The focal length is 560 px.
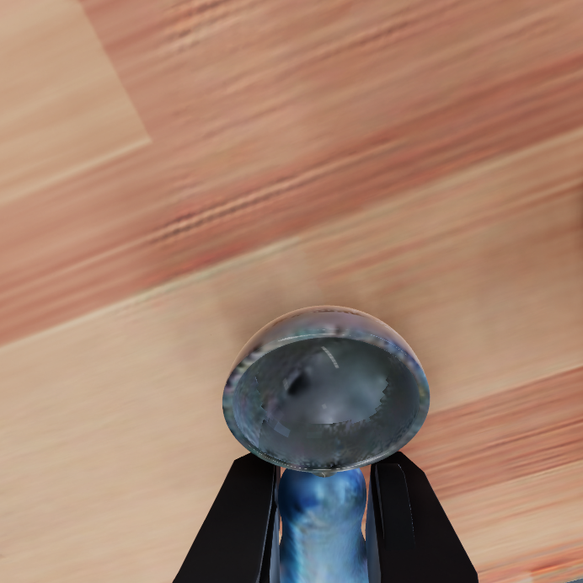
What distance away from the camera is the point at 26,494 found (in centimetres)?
16.3

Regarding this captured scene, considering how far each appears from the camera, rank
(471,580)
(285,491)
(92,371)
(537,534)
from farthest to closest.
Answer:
(537,534)
(92,371)
(285,491)
(471,580)

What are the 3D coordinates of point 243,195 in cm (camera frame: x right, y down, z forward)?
(-1.0, -2.1, 12.1)

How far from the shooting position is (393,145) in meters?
0.115

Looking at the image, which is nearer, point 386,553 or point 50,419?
point 386,553

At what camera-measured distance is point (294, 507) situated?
0.370ft

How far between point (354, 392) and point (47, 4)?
0.314 feet

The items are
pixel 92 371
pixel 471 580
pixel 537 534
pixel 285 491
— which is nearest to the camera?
pixel 471 580

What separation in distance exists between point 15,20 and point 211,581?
106mm

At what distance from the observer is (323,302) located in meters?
0.132

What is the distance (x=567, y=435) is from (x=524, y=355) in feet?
0.099

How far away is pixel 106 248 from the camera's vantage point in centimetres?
12.7

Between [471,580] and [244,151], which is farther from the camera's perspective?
[244,151]

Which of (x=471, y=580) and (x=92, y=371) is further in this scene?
(x=92, y=371)

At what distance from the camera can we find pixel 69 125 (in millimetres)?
115

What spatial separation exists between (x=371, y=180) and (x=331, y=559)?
0.262 ft

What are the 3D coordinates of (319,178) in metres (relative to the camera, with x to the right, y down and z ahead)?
(0.006, -0.024, 0.118)

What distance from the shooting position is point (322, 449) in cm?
11.4

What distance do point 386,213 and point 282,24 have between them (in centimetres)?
4.4

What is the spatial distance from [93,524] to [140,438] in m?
0.036

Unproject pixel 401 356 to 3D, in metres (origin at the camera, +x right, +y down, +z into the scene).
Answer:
(0.019, 0.011, 0.094)

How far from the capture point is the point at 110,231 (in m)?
0.125

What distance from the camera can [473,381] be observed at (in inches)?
5.58
